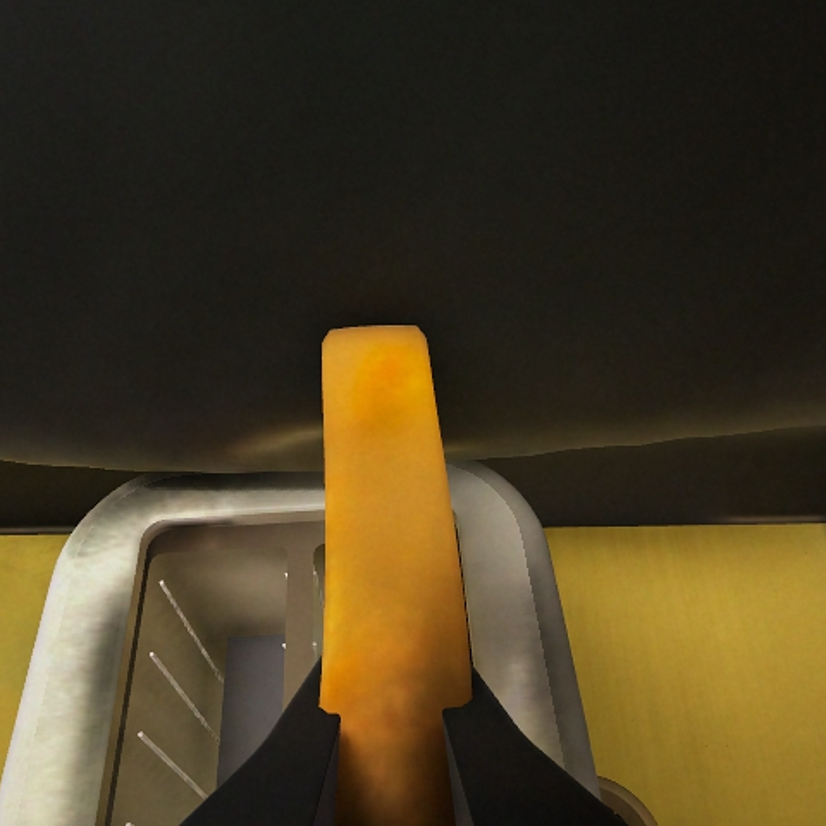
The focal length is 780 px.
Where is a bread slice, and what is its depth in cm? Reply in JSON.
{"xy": [415, 654], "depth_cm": 8.9}
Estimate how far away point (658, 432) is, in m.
0.196
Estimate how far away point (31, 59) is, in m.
0.112
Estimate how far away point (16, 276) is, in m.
0.138
